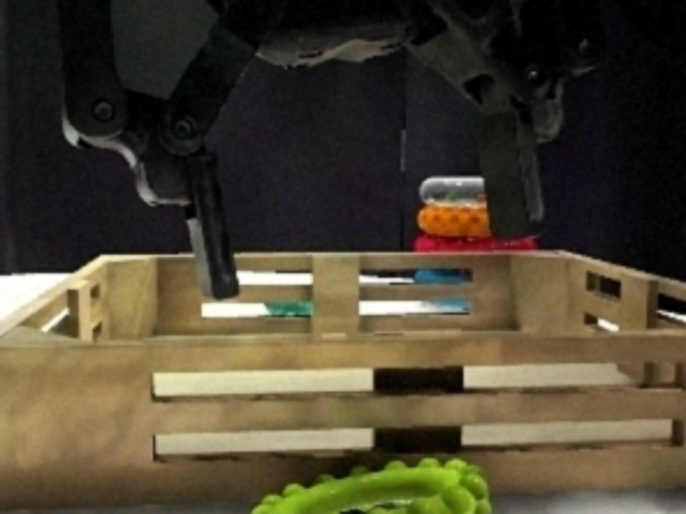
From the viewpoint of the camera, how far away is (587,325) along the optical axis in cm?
51.1

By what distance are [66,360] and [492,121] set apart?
150mm

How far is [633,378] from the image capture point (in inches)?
17.22

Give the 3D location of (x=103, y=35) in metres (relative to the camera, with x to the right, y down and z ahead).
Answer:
(-0.058, -0.053, 0.206)

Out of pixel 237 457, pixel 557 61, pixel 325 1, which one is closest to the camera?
pixel 325 1

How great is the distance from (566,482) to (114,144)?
0.184 metres

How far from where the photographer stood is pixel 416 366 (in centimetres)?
28.0

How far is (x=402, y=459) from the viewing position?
283 millimetres

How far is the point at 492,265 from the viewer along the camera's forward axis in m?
0.561

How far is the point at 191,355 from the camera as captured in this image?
27.1 centimetres

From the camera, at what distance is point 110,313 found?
20.02 inches

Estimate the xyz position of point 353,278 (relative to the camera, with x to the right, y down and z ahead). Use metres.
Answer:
(0.007, 0.014, 0.546)

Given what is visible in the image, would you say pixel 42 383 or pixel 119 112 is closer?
pixel 119 112

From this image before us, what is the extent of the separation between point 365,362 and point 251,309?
0.394 metres

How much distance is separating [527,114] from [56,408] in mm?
169

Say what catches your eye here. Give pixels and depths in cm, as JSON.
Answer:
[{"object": "wooden tray", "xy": [534, 380], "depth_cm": 43.3}, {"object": "orange ring", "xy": [473, 225], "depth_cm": 65.2}]

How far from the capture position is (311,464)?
10.99 inches

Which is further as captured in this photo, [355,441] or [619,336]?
[355,441]
